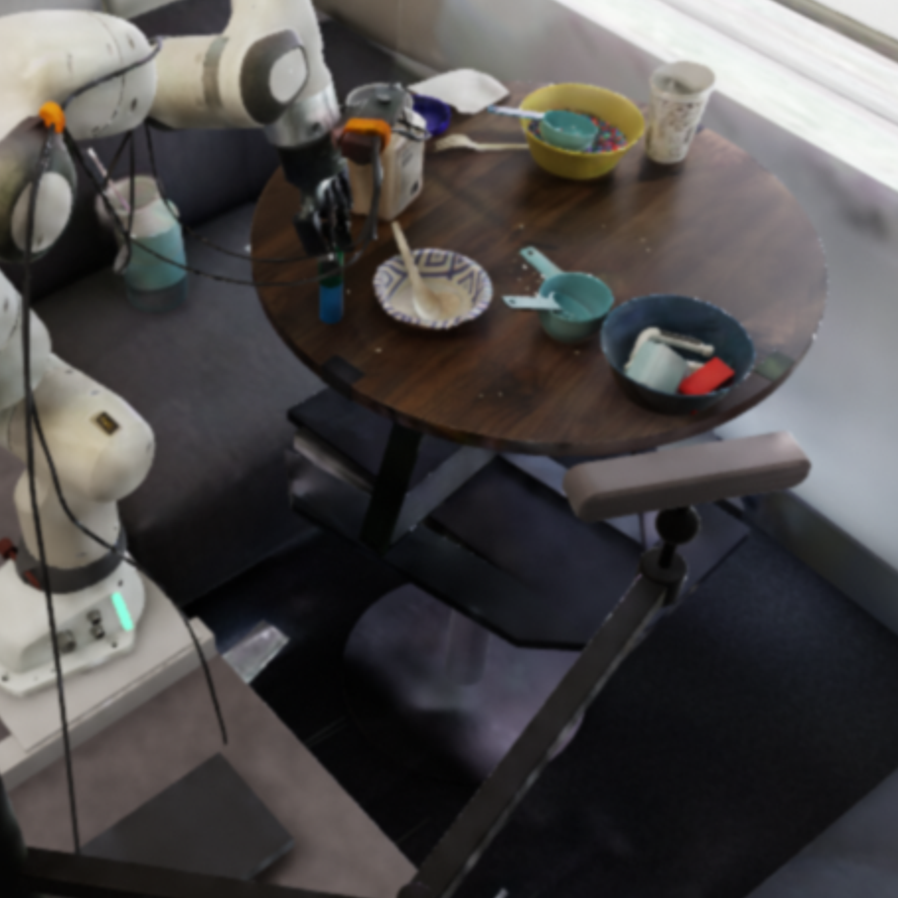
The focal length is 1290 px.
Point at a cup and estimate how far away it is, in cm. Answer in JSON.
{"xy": [677, 99], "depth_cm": 176.7}
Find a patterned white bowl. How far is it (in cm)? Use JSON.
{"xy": [391, 273], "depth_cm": 166.5}
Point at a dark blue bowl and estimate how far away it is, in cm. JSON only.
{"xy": [705, 330], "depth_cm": 156.4}
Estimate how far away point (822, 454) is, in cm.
253.7
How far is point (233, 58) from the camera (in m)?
1.313
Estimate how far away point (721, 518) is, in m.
1.947
